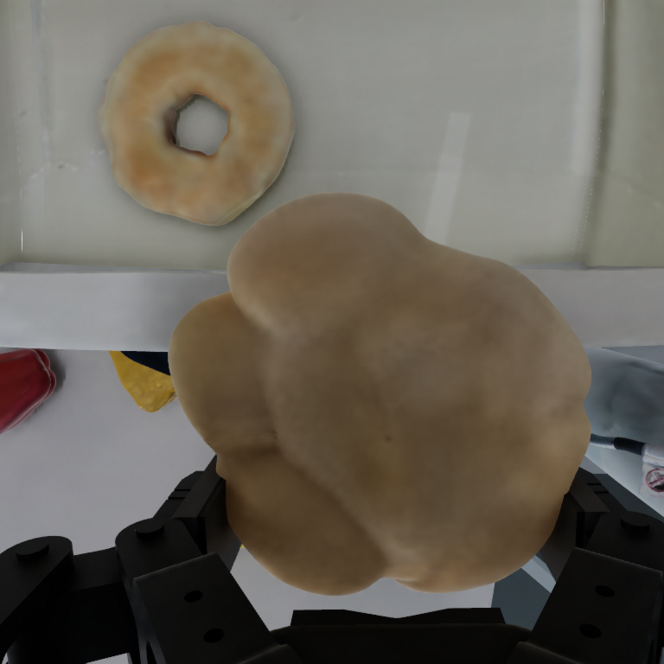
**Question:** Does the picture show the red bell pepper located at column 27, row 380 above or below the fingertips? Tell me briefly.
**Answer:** In the picture, the red bell pepper located at column 27, row 380 is above the fingertips.

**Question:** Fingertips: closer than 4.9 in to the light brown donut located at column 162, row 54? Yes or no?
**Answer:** no

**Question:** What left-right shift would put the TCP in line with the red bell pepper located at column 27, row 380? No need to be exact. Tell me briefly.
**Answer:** Around 11 in to the left.

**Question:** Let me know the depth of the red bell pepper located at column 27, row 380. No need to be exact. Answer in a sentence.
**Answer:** I'd say 17 in.

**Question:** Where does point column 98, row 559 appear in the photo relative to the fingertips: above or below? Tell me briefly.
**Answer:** In the photo, point column 98, row 559 is below the fingertips.

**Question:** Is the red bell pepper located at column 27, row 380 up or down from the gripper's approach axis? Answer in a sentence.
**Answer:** Go down.

